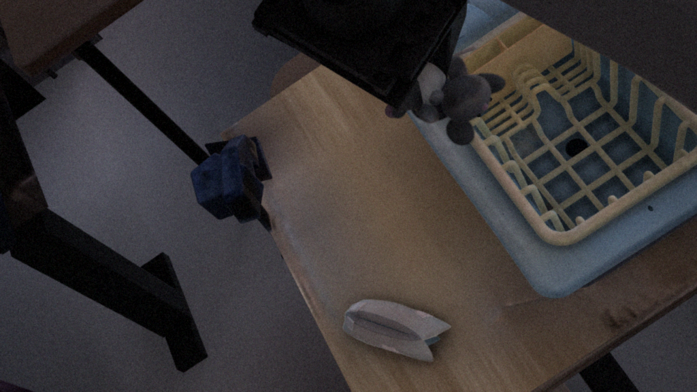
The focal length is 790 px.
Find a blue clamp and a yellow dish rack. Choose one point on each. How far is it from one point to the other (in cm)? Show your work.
Blue clamp: pixel (222, 187), depth ≈ 67.4 cm
Yellow dish rack: pixel (523, 58), depth ≈ 62.0 cm
Difference in the image plane ≈ 26.5 cm
Depth difference = 67.4 - 62.0 = 5.4 cm
Distance = sqrt(difference in the image plane^2 + depth difference^2) = sqrt(26.5^2 + 5.4^2) = 27.0 cm
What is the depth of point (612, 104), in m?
0.61
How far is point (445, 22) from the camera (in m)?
0.43
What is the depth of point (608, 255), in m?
0.52
